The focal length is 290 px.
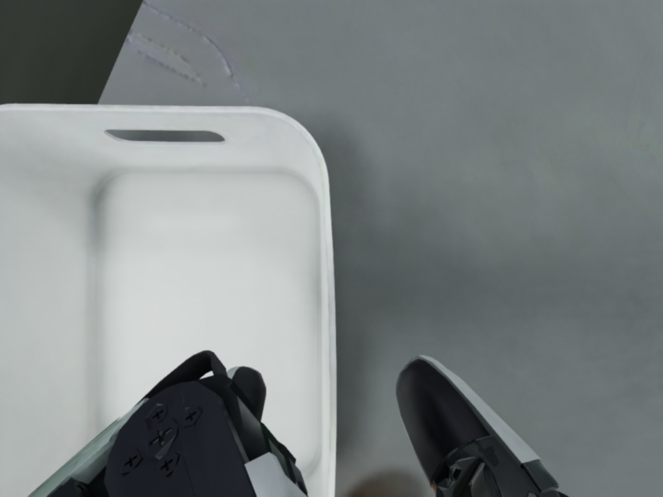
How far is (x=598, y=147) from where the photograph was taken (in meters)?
0.236

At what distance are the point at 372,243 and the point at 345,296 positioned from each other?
1.94 inches

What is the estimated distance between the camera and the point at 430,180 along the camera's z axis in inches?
9.30

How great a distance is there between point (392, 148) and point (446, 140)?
0.046m

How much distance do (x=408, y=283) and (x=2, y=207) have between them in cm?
27.6

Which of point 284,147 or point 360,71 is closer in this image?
point 284,147

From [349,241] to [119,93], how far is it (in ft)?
0.743

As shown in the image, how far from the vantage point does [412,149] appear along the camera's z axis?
0.775ft

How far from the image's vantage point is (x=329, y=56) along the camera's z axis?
23.6 cm

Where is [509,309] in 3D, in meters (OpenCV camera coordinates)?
(0.148, 0.051, 0.236)

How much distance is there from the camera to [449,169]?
9.30 inches

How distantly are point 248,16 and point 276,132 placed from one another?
5.80 inches

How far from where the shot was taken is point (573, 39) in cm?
23.6

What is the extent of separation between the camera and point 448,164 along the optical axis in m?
0.236

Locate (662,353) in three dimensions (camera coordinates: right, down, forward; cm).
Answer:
(27.4, 8.7, 23.6)

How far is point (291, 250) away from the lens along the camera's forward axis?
234 millimetres

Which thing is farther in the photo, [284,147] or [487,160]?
[487,160]

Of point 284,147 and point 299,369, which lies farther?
point 299,369

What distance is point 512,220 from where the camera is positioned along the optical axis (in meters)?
0.236

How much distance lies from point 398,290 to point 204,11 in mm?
282

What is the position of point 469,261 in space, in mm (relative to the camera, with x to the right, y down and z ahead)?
(114, 11, 236)
